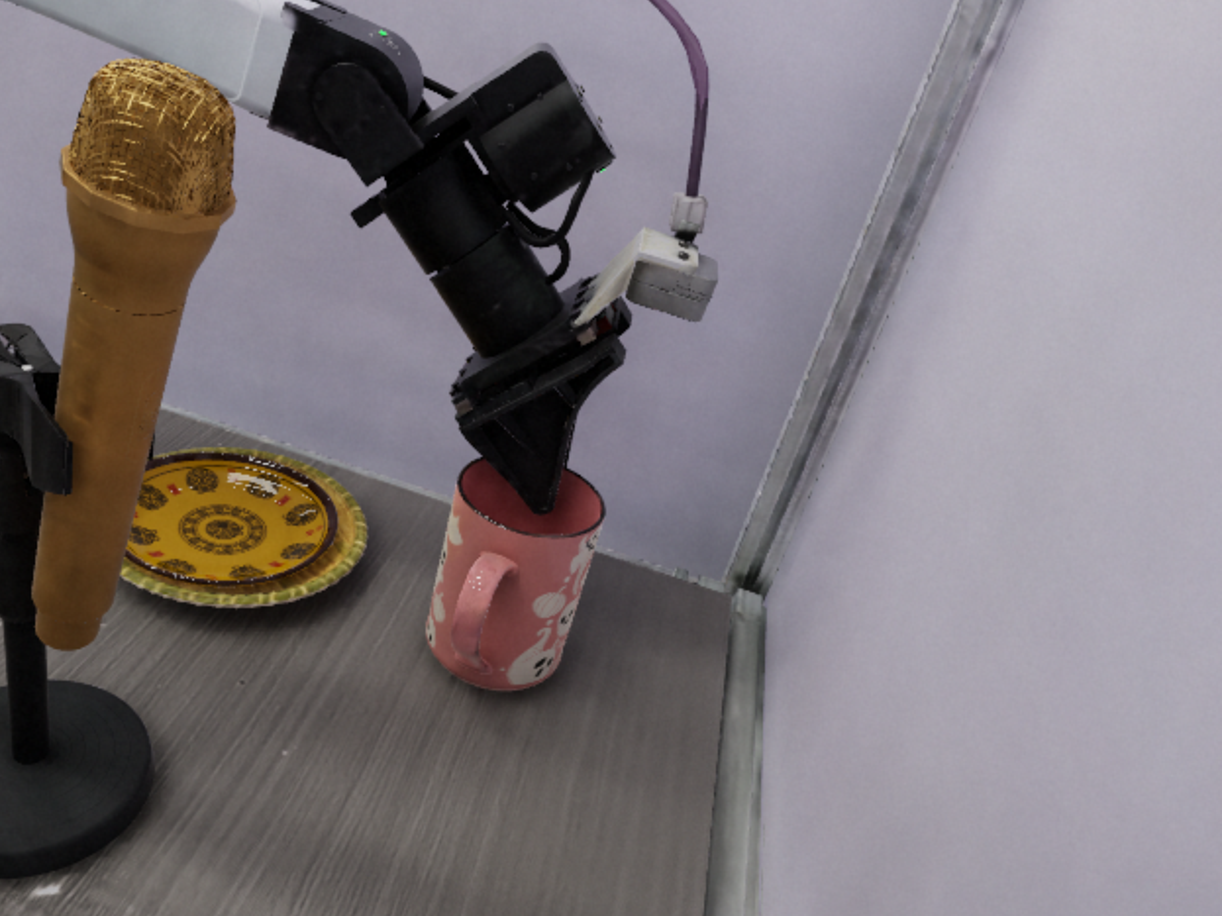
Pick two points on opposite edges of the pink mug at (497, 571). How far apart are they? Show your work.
Physical size ~ 8.5 cm
Edge pixels: (439, 559), (582, 590)
Apparent size = sqrt((582 - 439)**2 + (590 - 559)**2) = 146 px
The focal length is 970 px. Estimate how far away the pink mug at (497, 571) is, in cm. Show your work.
Distance = focal length * physical size / apparent size = 970 * 8.5 / 146 = 56.5 cm
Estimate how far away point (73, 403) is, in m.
0.316
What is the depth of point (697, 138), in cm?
51.5
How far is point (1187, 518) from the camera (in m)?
0.243
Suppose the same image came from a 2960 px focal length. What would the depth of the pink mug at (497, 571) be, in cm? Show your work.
Distance = focal length * physical size / apparent size = 2960 * 8.5 / 146 = 172.3 cm
